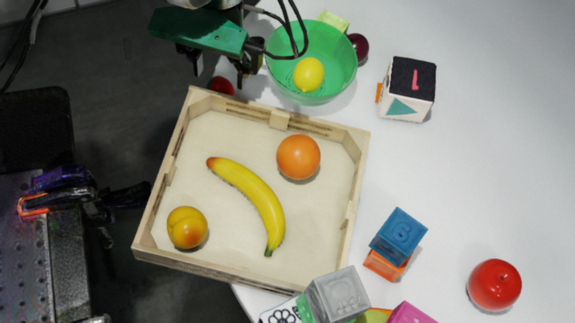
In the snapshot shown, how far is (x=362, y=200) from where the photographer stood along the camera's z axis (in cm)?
96.7

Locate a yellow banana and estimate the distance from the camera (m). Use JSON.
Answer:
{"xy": [258, 191], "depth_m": 0.907}

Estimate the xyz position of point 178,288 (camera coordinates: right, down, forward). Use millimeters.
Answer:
(-290, 340, 1599)

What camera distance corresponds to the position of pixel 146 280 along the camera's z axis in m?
1.598

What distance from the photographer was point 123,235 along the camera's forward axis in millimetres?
1644

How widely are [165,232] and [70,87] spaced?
1.088 metres

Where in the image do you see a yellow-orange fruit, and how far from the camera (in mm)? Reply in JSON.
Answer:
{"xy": [193, 229], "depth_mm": 851}

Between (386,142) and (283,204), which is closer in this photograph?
(283,204)

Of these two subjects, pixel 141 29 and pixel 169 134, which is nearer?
pixel 169 134

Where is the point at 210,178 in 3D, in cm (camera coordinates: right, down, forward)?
(-12.2, 2.7, 94.7)

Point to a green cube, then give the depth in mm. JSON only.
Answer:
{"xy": [308, 314], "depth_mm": 766}

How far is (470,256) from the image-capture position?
94.5 cm

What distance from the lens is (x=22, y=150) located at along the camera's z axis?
884 mm

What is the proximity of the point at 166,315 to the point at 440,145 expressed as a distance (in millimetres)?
899

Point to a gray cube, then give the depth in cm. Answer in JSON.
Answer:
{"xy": [335, 302], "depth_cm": 70.3}

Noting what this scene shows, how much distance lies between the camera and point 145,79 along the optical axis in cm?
186.6

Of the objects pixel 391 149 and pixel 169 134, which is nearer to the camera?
pixel 391 149

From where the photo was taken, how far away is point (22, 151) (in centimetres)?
88.4

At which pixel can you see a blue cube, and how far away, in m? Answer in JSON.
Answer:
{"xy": [392, 235], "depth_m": 0.832}

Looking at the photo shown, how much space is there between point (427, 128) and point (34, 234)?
648 millimetres

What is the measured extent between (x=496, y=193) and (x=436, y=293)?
0.211 metres

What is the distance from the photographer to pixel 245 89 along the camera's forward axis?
1032 mm

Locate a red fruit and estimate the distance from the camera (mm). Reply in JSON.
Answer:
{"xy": [502, 288], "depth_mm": 849}
